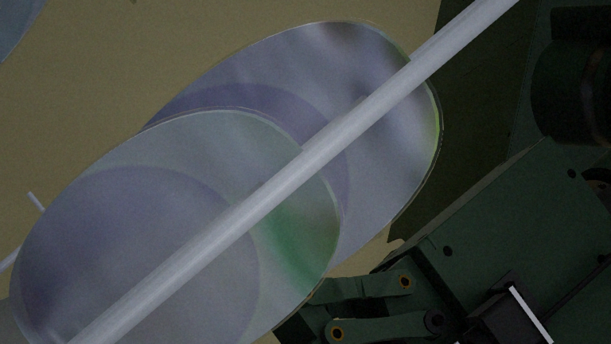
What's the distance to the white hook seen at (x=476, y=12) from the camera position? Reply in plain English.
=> That's 34.3 cm.
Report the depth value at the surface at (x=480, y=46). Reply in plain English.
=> I'd estimate 164.6 cm.
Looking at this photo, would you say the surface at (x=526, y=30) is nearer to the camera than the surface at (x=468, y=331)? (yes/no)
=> No
